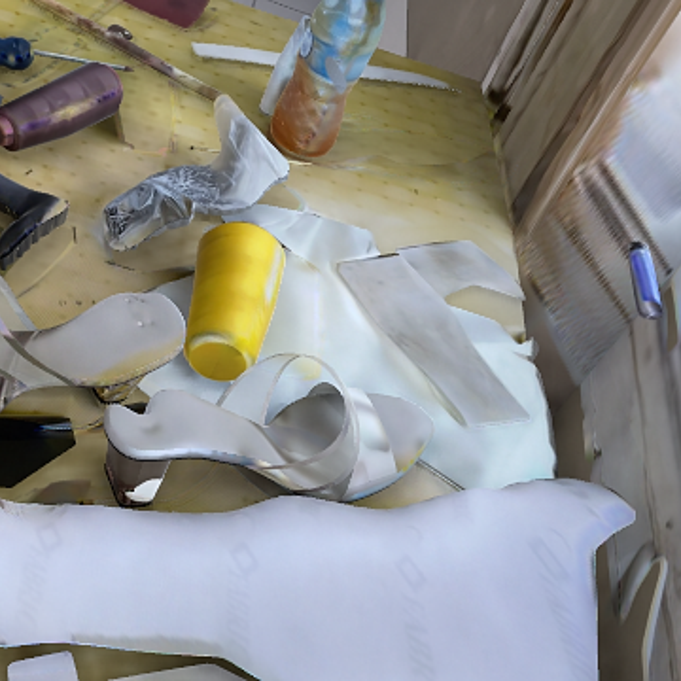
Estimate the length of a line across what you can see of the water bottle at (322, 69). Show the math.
True span ≈ 5.6 cm
Endpoints: (297, 60), (355, 83)
Span in the image = √((355 - 297)² + (83 - 60)²) = 62 px
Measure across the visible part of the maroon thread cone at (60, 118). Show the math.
True span ≈ 4.7 cm
Endpoints: (44, 85), (69, 136)
Span in the image = √((69 - 44)² + (136 - 85)²) = 57 px
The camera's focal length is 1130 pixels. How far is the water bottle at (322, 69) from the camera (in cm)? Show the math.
Distance = focal length · true span / span in the image = 1130 · 5.6 / 62 = 102.1 cm
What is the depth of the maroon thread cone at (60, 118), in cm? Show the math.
Distance = focal length · true span / span in the image = 1130 · 4.7 / 57 = 93.2 cm
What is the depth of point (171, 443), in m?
0.70
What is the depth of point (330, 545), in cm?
72.2
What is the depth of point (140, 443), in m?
0.69
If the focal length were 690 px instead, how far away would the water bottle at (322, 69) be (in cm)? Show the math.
Distance = focal length · true span / span in the image = 690 · 5.6 / 62 = 62.3 cm
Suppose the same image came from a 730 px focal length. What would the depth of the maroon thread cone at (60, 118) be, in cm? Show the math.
Distance = focal length · true span / span in the image = 730 · 4.7 / 57 = 60.2 cm
